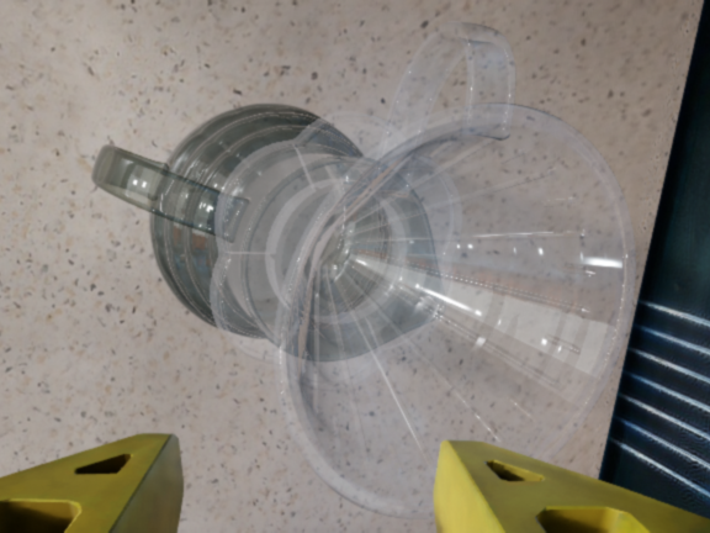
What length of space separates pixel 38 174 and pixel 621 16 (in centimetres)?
33.5

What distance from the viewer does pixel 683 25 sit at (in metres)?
0.41

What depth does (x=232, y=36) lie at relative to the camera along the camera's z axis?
0.28 meters

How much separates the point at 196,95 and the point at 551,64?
0.681 ft

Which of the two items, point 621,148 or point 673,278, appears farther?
point 673,278

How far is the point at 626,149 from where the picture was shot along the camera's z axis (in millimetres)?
412

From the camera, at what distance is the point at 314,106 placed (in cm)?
30.7

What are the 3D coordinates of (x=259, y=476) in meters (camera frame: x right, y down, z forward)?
(-0.053, 0.116, 0.344)

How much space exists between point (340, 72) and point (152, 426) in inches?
7.81

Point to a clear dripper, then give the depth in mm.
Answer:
[517, 307], 196 mm

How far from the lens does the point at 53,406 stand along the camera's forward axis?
0.927 ft

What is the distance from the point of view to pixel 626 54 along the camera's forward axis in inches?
15.44

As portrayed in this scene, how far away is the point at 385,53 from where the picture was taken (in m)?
0.32

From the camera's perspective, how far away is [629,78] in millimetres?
398

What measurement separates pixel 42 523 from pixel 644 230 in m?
0.44

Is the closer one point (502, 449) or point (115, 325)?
point (502, 449)

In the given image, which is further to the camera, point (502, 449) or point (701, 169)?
point (701, 169)

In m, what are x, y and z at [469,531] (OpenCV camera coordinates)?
(0.014, 0.032, 0.077)
